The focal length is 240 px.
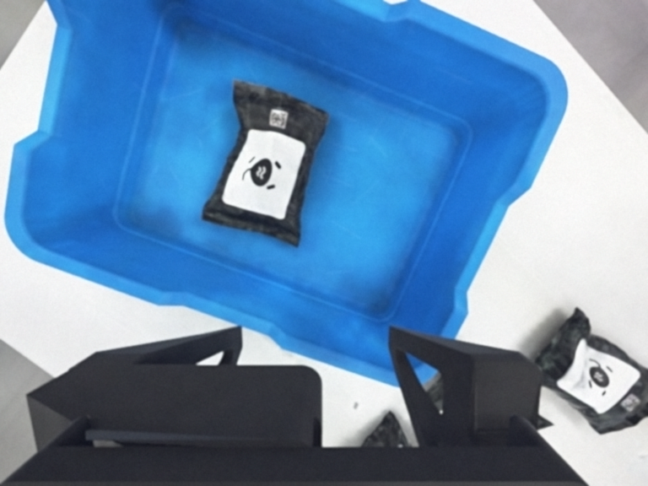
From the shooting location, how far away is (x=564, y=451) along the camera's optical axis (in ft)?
0.898

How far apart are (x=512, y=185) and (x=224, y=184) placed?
0.690ft

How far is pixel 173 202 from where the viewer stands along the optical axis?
230 mm

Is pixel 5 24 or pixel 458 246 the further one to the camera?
pixel 5 24

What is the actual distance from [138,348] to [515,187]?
21.3cm

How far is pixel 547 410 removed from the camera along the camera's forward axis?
0.872 feet

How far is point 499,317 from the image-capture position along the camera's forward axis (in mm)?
250

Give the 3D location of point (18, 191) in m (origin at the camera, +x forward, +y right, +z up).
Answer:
(0.156, -0.198, 0.033)

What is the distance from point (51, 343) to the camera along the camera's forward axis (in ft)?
0.839

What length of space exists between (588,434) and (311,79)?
18.82 inches

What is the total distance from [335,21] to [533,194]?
230 mm

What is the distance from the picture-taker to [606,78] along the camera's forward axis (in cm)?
89.2

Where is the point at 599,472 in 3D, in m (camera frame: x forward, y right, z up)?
(0.278, 0.318, -0.266)

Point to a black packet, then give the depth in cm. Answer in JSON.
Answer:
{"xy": [256, 161], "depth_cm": 19.8}

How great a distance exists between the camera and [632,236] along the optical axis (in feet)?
0.776

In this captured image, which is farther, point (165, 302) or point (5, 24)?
point (5, 24)

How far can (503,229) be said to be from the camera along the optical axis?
23.6 centimetres

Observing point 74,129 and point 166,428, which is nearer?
point 166,428
